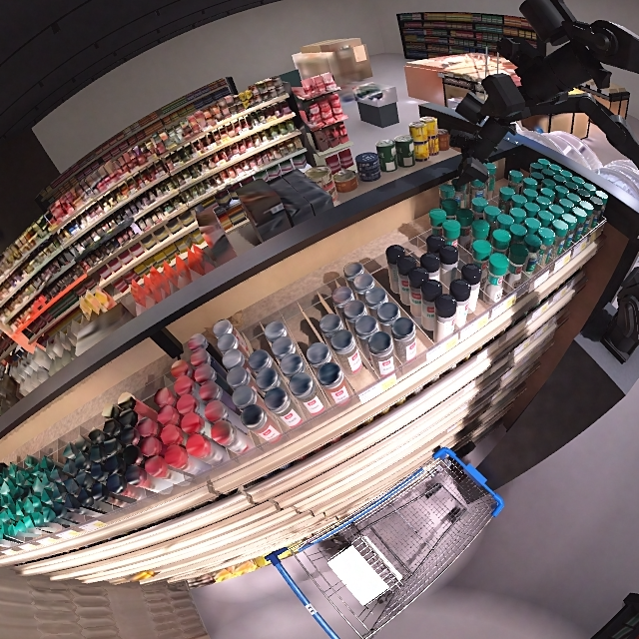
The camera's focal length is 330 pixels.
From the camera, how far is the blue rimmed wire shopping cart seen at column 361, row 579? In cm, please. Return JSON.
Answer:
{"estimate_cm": 104.4}
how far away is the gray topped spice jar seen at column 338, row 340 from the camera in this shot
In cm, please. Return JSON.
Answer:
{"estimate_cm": 55.8}
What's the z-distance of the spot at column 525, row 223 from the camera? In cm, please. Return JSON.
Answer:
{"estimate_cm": 60.3}
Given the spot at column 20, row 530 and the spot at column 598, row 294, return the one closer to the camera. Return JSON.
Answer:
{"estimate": "spot at column 20, row 530"}
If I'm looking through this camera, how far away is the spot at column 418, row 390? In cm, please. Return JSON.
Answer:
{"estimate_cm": 73.2}
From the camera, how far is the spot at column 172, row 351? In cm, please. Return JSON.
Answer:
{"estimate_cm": 77.0}
